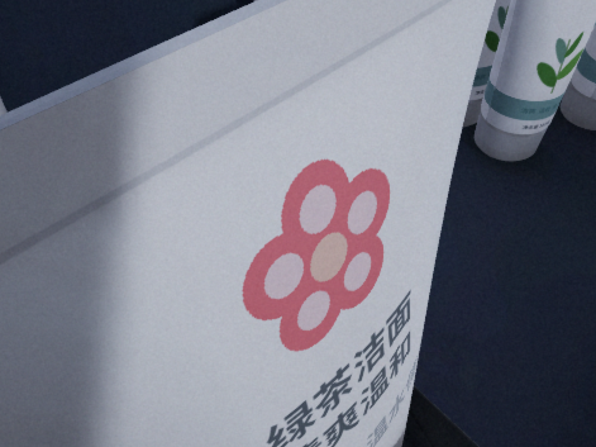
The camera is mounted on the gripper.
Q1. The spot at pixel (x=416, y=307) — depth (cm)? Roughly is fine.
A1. Roughly 6 cm.

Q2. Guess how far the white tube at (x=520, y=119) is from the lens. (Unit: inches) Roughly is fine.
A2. Roughly 10 in.

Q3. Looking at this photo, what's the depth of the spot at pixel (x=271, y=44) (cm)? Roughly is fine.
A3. Roughly 3 cm.

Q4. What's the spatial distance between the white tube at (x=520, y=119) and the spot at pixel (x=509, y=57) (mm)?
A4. Roughly 35 mm.

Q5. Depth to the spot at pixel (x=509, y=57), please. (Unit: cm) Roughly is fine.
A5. Roughly 24 cm.

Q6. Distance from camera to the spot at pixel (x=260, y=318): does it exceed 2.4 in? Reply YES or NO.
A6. NO.

